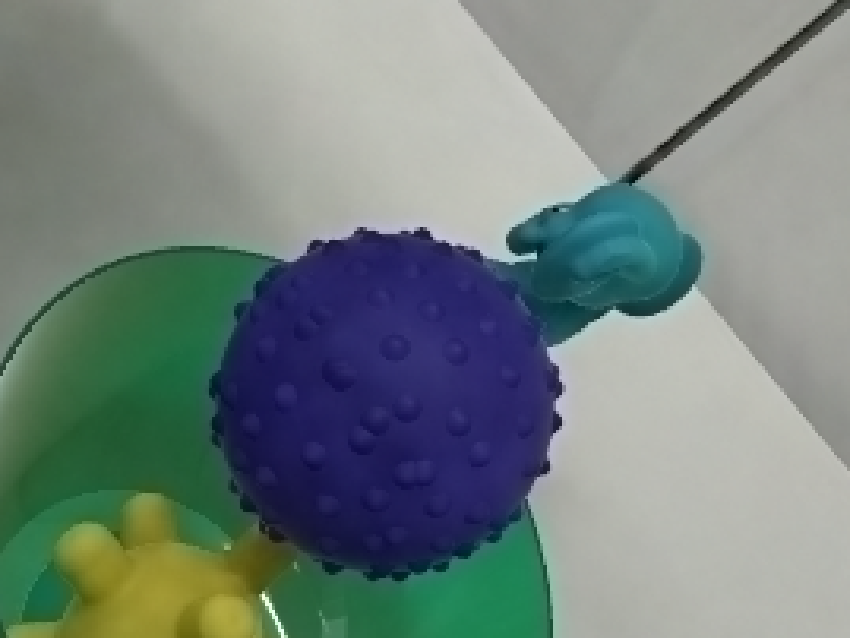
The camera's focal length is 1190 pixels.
**Question:** What's the purple round toy near (364, 371)'s width in cm?
**Answer:** About 7.7cm.

**Question:** Compute the depth of the purple round toy near (364, 371) in camera coordinates. I need it in cm.
**Answer:** About 25.3cm.

